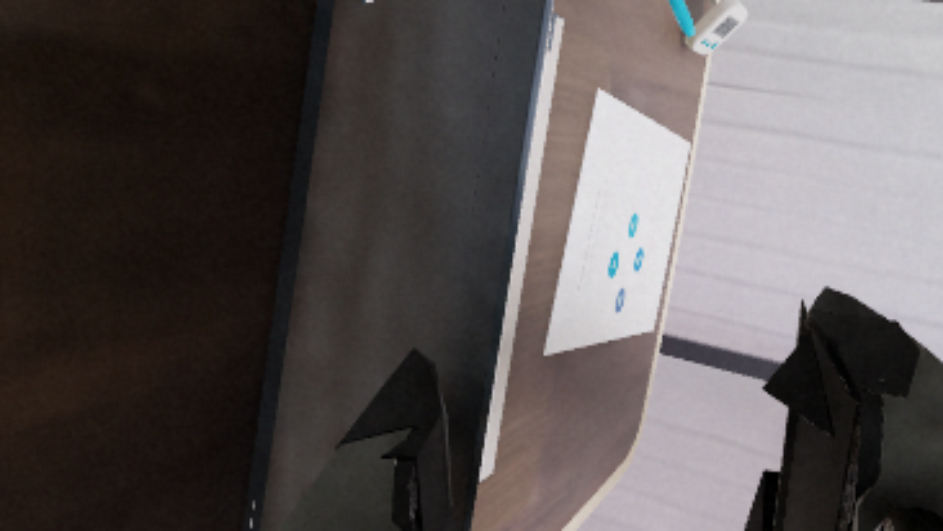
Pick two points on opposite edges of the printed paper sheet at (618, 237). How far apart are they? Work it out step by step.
Real span ≈ 20.9 cm
Edges: (598, 342), (643, 116)
Apparent span = √((643 − 598)² + (342 − 116)²) = 230 px
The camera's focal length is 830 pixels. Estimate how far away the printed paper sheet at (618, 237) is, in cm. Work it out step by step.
Distance = focal length × real span ÷ apparent span = 830 × 20.9 ÷ 230 = 75.4 cm
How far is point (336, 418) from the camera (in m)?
0.236
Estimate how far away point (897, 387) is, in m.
0.100
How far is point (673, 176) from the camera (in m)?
0.878
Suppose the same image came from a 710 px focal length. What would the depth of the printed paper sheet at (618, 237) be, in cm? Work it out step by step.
Distance = focal length × real span ÷ apparent span = 710 × 20.9 ÷ 230 = 64.5 cm
